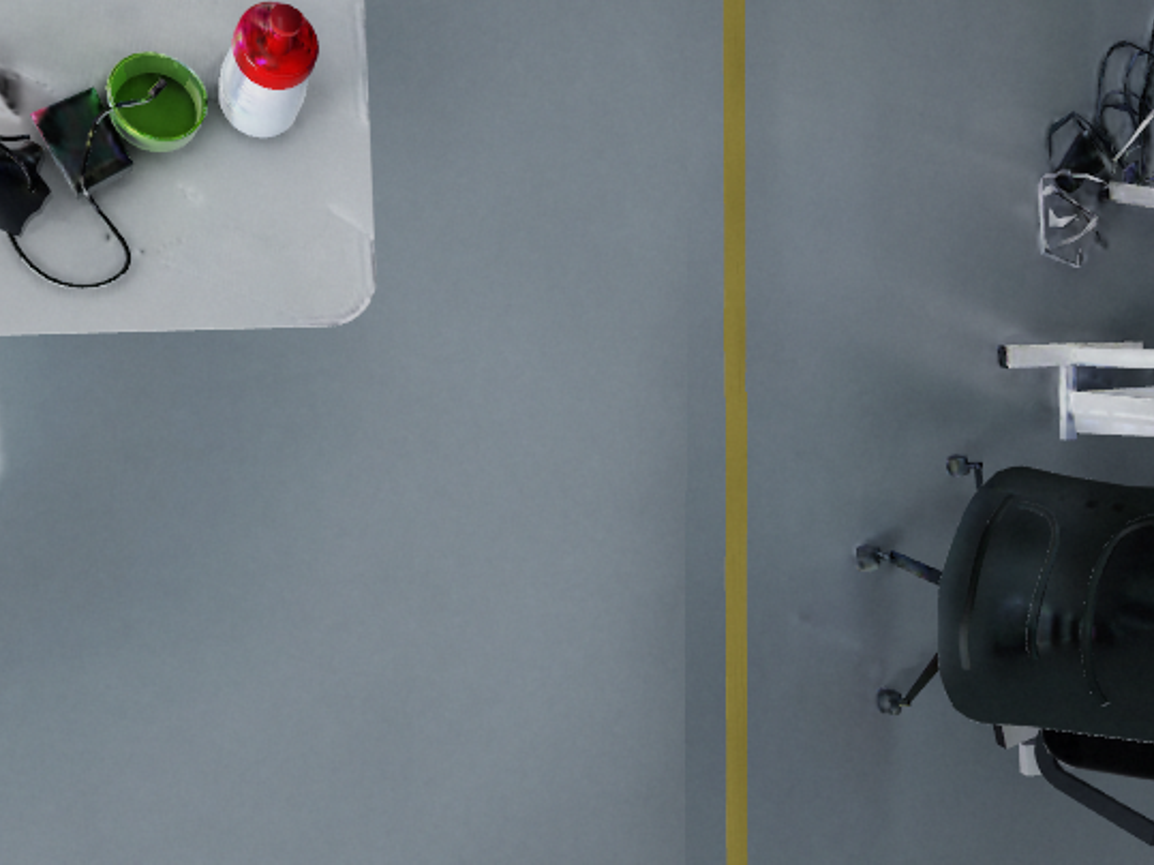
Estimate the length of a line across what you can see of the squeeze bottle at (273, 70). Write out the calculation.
Actual span ≈ 5.3 cm
Edge pixels: (227, 55), (308, 82)
Span in pixels = √((308 − 227)² + (82 − 55)²) = 85 px
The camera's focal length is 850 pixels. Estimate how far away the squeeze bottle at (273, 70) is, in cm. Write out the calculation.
Depth = focal length × actual span ÷ span in pixels = 850 × 5.3 ÷ 85 = 53.0 cm
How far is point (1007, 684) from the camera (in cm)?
127.9
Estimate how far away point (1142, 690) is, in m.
1.090
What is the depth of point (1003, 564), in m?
1.333
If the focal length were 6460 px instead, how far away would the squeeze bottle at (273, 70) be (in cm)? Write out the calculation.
Depth = focal length × actual span ÷ span in pixels = 6460 × 5.3 ÷ 85 = 402.8 cm
